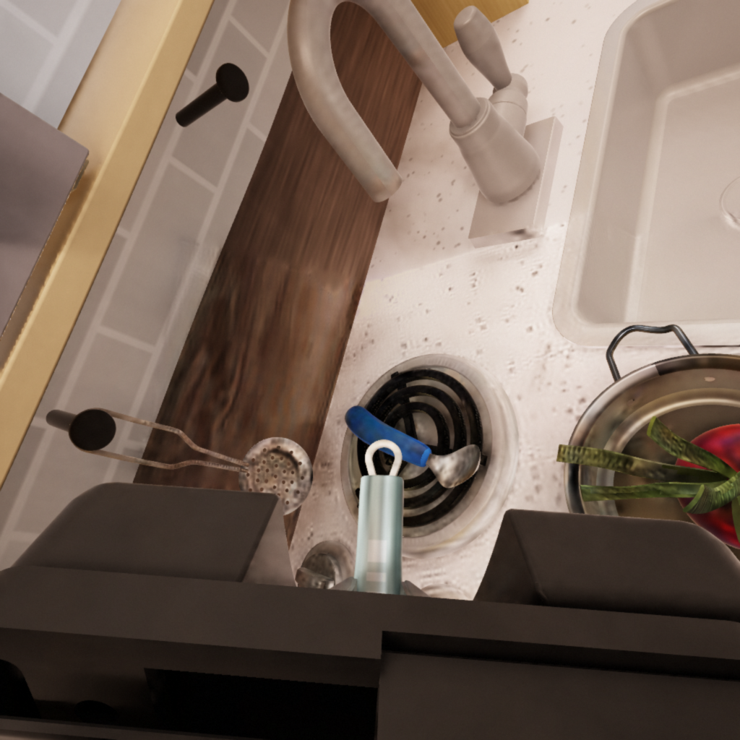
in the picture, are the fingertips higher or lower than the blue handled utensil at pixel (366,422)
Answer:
lower
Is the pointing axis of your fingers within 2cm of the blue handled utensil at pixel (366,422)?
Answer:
nope
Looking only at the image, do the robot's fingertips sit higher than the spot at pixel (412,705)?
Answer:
yep
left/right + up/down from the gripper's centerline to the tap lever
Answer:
6.0cm right, then 17.0cm up
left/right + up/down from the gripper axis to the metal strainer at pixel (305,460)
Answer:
5.1cm left, then 5.8cm down
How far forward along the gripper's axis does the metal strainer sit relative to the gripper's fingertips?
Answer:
14.3cm
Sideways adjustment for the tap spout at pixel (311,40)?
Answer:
3.5cm left
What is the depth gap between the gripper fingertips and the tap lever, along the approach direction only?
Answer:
26.2cm
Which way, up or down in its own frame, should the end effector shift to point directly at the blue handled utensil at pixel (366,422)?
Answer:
down
